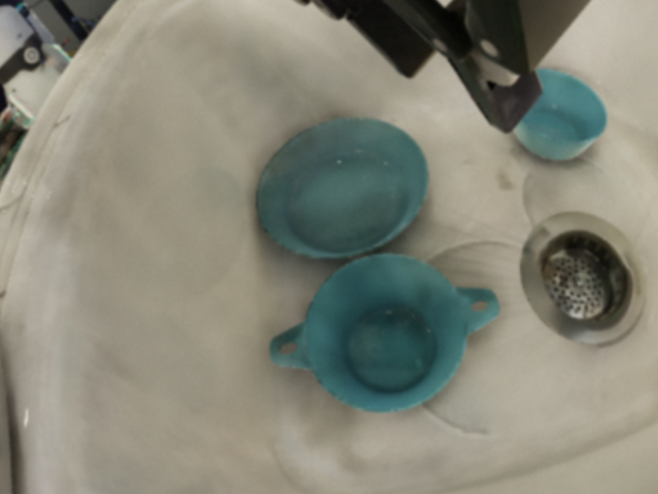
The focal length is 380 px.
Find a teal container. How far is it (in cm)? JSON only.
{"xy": [419, 329], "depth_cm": 26.5}
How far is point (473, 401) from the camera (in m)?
0.235
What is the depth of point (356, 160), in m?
0.345
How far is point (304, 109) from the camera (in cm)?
34.2
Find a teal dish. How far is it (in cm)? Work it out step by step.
Position in the image: (347, 167)
Endpoints: (258, 216), (426, 160)
Apparent size = √((426 − 258)² + (216 − 160)²) = 177 px
Actual size ≈ 14.6 cm
Depth = focal length × actual size ÷ apparent size = 380 × 14.6 ÷ 177 = 31.3 cm
